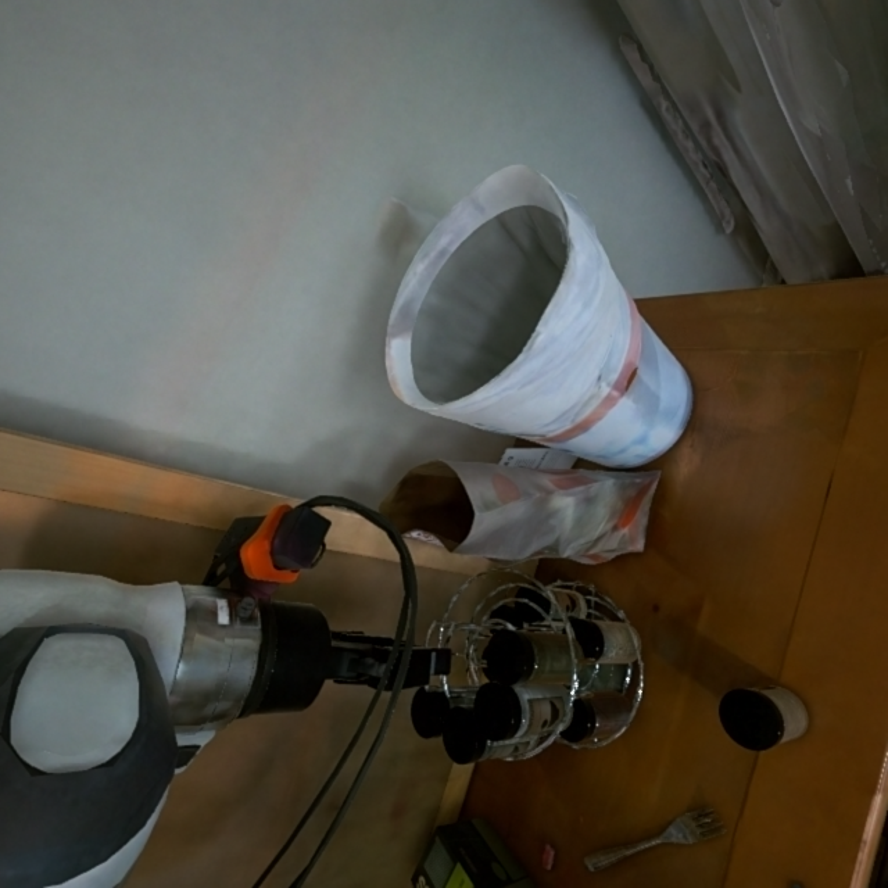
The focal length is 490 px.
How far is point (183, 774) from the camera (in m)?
0.460
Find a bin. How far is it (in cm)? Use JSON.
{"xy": [551, 330], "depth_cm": 36.9}
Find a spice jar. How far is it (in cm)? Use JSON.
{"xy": [552, 655], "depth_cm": 42.5}
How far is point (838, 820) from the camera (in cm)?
40.8
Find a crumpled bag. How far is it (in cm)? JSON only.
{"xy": [461, 491], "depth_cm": 60.6}
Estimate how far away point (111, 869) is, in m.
0.187
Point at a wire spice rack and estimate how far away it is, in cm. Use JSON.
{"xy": [618, 676], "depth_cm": 56.2}
